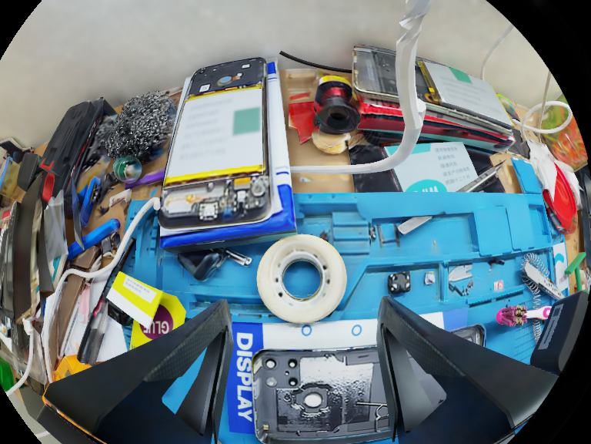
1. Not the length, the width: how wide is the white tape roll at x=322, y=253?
5.3 cm
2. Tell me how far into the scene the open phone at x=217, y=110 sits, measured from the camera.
15.3 cm
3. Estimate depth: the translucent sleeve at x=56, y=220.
13.3 cm
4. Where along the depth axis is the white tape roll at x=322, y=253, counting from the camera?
13.6 cm
